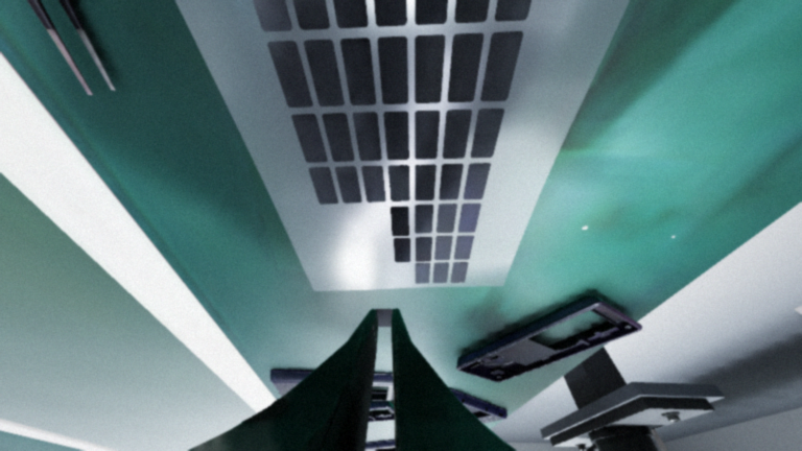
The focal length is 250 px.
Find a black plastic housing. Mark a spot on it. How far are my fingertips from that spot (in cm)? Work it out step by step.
Where the fingertips would meet: at (383, 307), depth ≈ 12.2 cm
Black plastic housing: at (502, 366), depth ≈ 23.0 cm
Ahead = object depth - fingertip depth = 23.0 - 12.2 = 10.8 cm
Right of the fingertips ≈ 10.3 cm
Down from the fingertips ≈ 9.2 cm
Total distance = √(ahead² + right² + down²) = √(10.8² + 10.3² + 9.2²) = 17.5 cm
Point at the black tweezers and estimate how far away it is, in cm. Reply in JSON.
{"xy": [33, 4], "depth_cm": 6.1}
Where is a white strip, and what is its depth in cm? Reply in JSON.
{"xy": [25, 164], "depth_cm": 10.0}
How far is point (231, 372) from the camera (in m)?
0.243
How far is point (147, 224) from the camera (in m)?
0.121
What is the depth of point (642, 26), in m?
0.072
